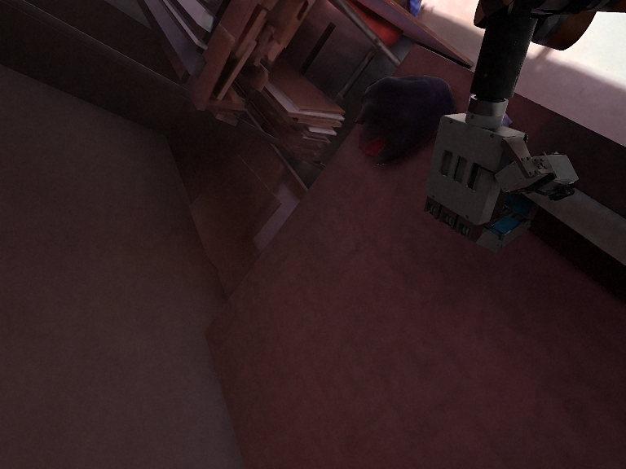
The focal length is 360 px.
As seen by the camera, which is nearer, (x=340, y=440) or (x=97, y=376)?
(x=340, y=440)

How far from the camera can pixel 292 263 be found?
1.17 m

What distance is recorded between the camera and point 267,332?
1.18m

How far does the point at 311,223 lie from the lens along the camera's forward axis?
1.15 metres

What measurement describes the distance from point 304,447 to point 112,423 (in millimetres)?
518

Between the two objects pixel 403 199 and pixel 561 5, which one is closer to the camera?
pixel 561 5

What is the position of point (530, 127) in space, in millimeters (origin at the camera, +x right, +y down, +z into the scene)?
(457, -226, 766)

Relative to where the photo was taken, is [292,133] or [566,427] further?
[292,133]

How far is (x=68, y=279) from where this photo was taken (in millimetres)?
1237

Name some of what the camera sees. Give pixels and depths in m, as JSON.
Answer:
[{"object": "board", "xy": [302, 99], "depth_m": 1.571}]

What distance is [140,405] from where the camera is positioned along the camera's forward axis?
3.481ft

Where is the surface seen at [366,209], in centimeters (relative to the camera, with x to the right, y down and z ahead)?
(14.9, -6.9, 101.6)

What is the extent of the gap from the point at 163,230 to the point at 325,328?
1123 mm

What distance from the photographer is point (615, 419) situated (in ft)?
1.89

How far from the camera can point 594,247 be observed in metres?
0.63

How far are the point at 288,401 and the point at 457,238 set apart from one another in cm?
65.7

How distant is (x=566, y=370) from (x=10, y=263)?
1500mm

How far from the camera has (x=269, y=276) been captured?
1238 millimetres
